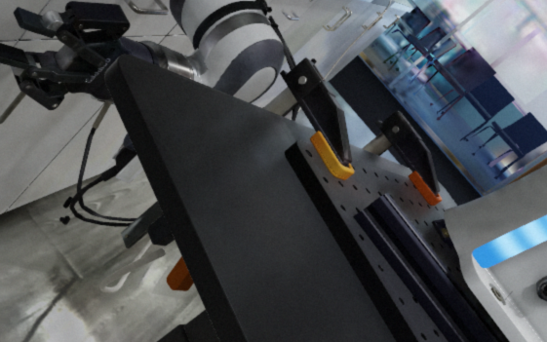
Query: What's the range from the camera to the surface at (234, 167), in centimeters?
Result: about 37.8 centimetres
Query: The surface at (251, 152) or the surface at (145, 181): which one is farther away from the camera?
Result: the surface at (145, 181)
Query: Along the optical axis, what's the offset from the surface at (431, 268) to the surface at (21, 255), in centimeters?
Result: about 90.3 centimetres
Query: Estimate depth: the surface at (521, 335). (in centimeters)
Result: about 39.9 centimetres
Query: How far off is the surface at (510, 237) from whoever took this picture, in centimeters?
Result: about 42.1 centimetres
